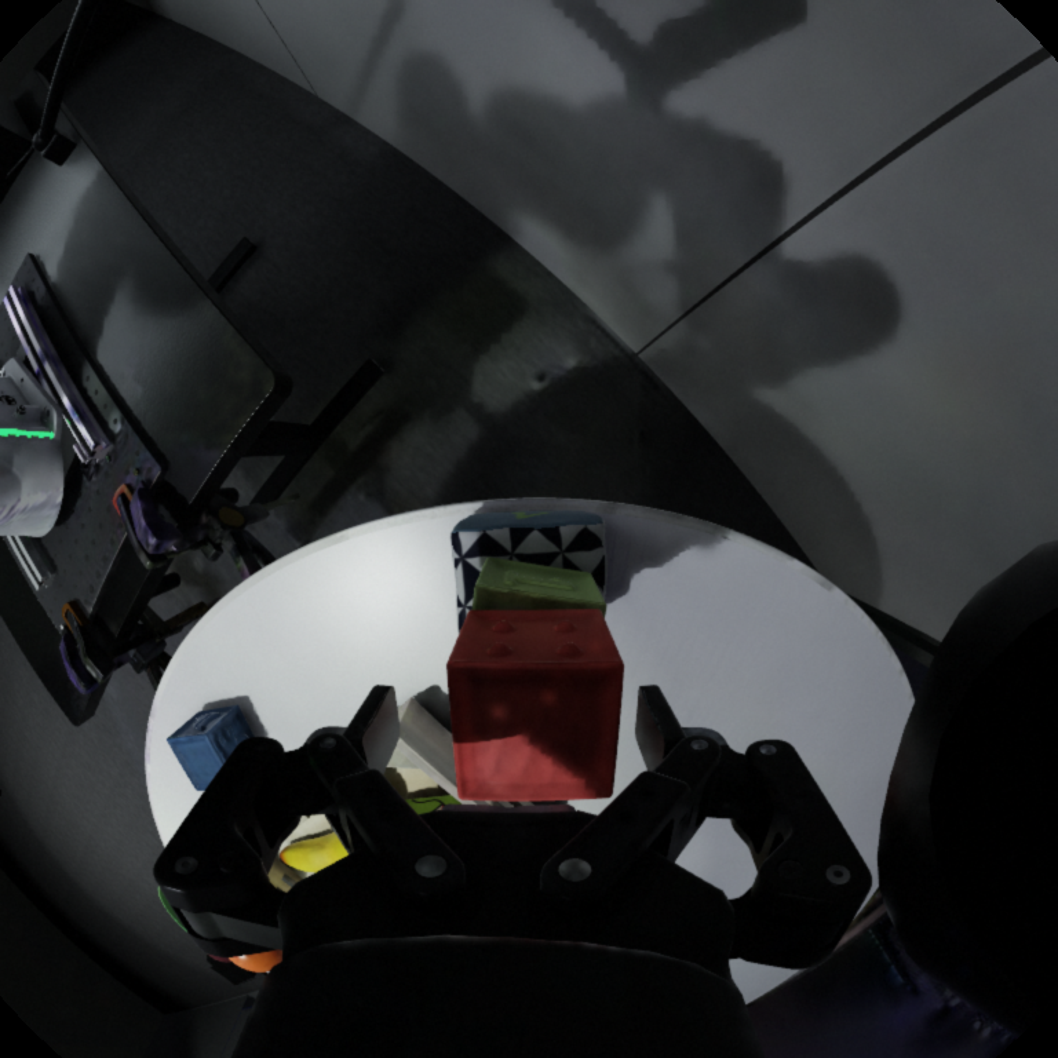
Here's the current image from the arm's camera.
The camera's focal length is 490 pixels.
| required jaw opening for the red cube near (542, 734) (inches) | 2.1 |
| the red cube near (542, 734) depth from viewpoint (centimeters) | 14.6 |
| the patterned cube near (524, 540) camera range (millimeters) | 241 |
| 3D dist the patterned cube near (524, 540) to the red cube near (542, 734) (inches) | 4.4 |
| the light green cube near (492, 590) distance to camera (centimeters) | 19.1 |
